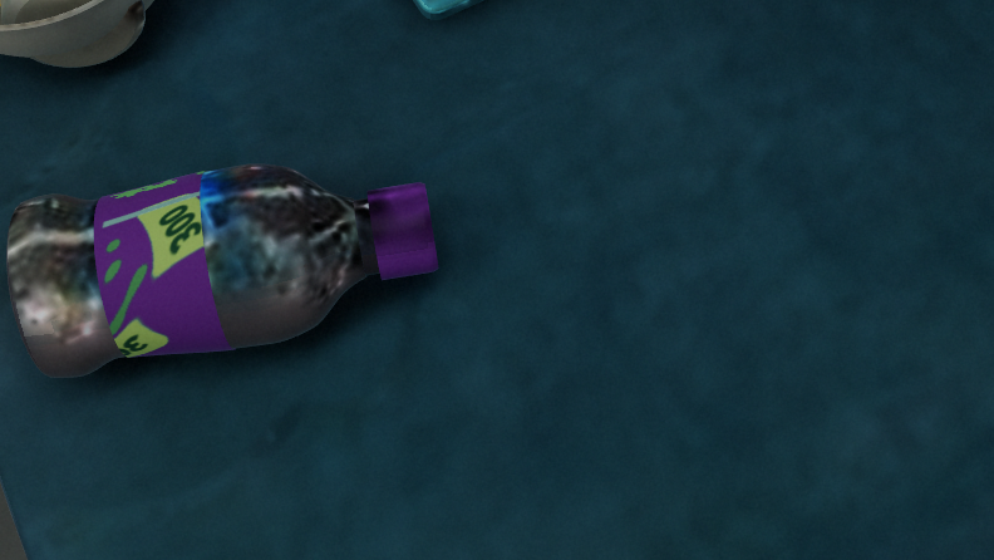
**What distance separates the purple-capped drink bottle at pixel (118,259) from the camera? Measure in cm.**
Roughly 41.6 centimetres

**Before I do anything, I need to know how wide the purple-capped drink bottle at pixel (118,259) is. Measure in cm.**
Roughly 5.8 centimetres

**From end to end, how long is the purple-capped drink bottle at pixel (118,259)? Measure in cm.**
Roughly 11.4 centimetres

